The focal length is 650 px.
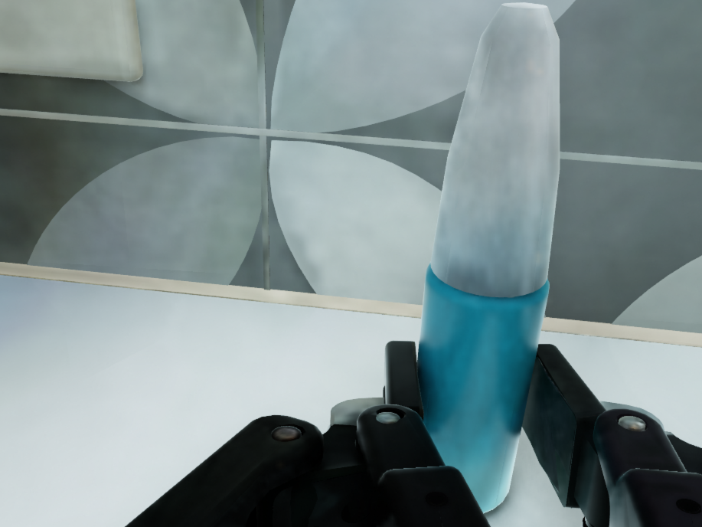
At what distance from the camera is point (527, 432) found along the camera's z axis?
6.23 inches

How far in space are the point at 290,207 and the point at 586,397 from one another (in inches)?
5.08

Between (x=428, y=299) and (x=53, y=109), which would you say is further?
(x=53, y=109)

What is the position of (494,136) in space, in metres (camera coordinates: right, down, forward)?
(0.026, -0.023, 0.120)

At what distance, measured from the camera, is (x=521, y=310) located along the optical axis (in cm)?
13.3

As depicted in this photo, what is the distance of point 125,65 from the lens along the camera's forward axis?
208 millimetres

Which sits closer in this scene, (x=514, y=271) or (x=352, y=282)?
(x=514, y=271)

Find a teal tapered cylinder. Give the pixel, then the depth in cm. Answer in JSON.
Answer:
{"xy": [497, 146], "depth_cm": 12.0}

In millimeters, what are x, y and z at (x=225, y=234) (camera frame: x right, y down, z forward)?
(-46, -11, 240)

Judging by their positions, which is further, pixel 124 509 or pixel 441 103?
pixel 441 103

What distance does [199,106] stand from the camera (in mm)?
218

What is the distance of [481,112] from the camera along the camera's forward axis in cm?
12.0

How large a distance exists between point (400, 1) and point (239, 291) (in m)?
0.12

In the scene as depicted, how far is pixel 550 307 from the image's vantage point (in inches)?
9.33

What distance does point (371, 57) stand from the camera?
204mm

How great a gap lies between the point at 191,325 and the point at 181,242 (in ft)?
0.11

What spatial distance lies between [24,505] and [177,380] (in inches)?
2.23

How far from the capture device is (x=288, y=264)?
24.3 centimetres
